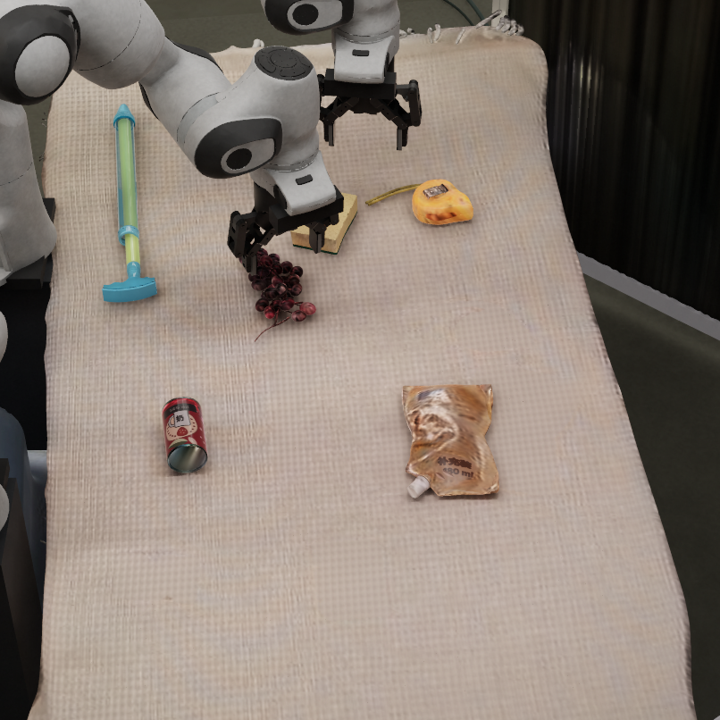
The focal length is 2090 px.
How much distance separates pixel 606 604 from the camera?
2.41 meters

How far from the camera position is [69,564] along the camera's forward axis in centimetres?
246.4

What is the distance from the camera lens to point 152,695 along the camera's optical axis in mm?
2325

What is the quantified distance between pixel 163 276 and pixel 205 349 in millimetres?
158

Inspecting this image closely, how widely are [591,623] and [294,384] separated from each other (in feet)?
1.73

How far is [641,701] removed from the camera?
230.7 cm

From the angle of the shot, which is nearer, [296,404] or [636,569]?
[636,569]

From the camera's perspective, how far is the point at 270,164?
253.2 cm

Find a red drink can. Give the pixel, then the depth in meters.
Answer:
[178,431], 2.546 meters

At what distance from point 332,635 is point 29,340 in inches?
29.78

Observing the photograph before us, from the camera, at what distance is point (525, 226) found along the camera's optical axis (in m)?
2.89

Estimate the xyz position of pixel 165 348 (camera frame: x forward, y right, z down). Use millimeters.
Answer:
(2725, -254, -15)

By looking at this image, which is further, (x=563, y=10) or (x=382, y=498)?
(x=563, y=10)

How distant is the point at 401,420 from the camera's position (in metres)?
2.62

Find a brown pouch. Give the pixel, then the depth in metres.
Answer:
[436,454], 2.549 metres

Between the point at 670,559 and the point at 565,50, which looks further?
the point at 565,50

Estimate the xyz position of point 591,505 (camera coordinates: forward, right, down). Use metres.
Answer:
(2.516, 0.279, 0.175)

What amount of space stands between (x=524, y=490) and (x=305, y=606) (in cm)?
31.6

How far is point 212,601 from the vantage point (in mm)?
2419
